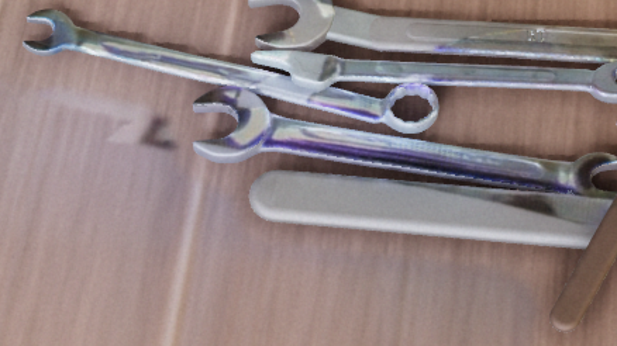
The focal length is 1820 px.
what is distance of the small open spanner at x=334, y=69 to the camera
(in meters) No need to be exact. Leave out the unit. 0.62
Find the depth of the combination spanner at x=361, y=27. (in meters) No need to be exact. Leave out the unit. 0.63
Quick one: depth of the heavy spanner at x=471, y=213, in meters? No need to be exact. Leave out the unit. 0.59
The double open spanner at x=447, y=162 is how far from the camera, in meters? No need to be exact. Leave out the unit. 0.60
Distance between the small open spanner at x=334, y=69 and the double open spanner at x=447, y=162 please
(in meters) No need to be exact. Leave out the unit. 0.05
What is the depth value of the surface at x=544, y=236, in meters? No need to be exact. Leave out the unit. 0.58
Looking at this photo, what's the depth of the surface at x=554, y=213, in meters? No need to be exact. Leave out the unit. 0.58
